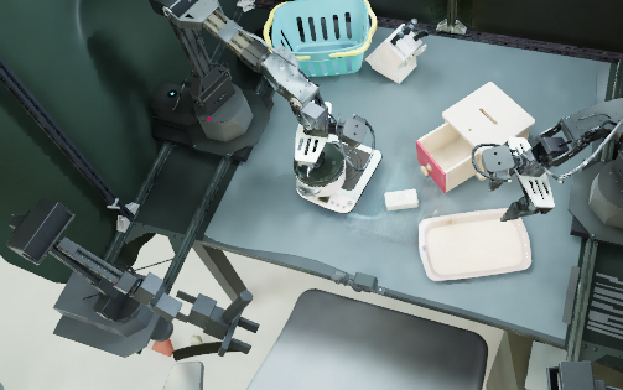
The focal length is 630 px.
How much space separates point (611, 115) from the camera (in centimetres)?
100.1

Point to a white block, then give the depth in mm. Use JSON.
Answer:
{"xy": [404, 203], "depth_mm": 1419}

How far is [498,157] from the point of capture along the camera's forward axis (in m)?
1.063

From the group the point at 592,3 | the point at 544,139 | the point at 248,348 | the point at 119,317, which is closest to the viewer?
the point at 544,139

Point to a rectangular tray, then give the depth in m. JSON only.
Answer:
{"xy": [479, 230], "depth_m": 1.377}

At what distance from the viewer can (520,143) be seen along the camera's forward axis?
114.8 cm

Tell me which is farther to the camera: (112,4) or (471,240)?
(112,4)

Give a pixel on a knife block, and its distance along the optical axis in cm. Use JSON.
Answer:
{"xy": [384, 65], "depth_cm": 159.5}

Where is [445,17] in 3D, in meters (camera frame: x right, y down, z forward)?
(0.352, -0.466, 1.652)

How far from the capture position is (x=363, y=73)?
165.4cm

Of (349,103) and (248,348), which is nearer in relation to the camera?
(248,348)

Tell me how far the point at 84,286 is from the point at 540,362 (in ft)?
3.330

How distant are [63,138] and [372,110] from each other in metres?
0.728

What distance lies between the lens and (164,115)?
1.612 meters

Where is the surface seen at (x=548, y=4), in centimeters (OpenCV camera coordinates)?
(56.8, -45.8, 149.9)

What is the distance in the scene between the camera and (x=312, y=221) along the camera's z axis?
1457 millimetres

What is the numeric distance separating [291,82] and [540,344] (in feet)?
2.672

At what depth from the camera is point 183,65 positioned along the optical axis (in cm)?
166.2

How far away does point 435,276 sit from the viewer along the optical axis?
133.0 cm

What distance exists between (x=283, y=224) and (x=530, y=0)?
80.3 centimetres
